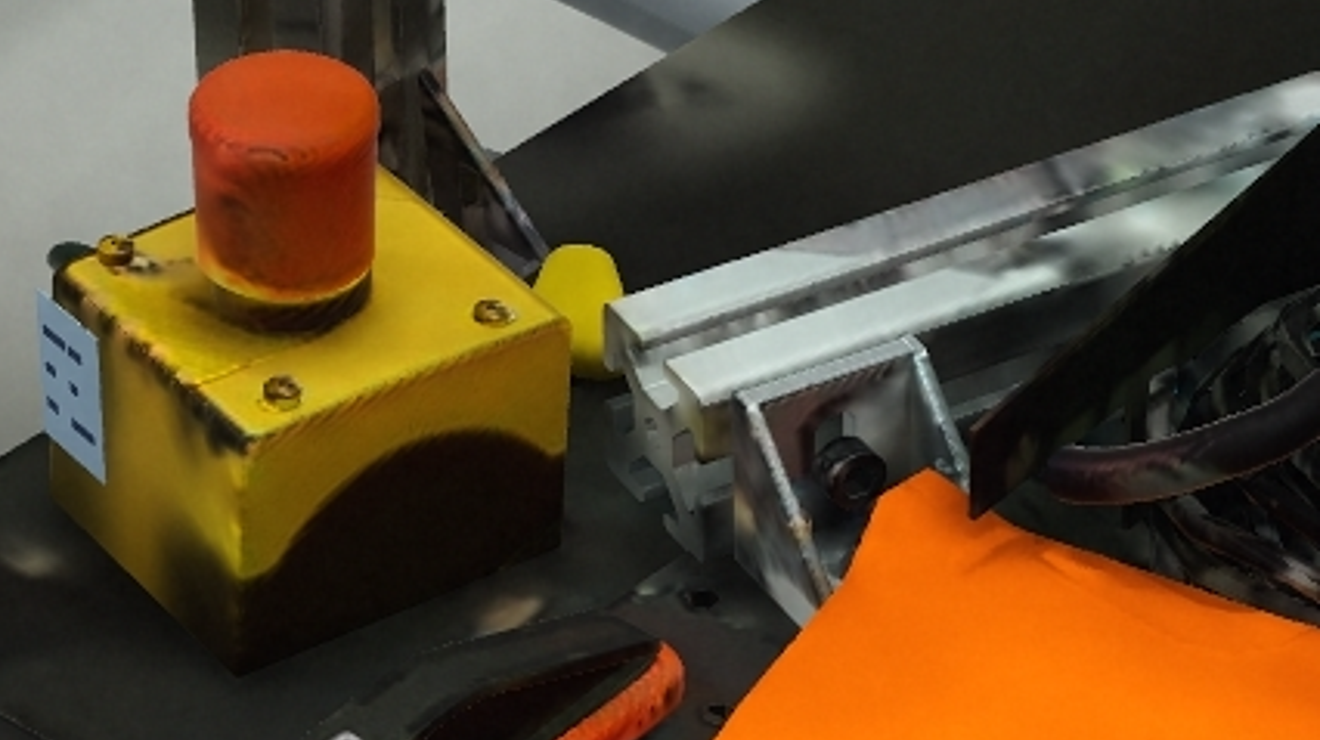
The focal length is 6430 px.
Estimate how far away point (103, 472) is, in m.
1.255
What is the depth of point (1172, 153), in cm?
128.4
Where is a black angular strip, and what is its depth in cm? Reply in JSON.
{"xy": [1222, 283], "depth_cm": 124.0}
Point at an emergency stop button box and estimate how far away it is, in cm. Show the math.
Pixel: (373, 444)
Edge pixels: (102, 546), (468, 238)
Size in pixels = sqrt((468 - 102)^2 + (546 - 238)^2) = 478 px
Physical size: about 9.4 cm
Distance from the camera = focal length * physical size / size in pixels = 6430 * 9.4 / 478 = 126.4 cm
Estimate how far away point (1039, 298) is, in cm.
124.7
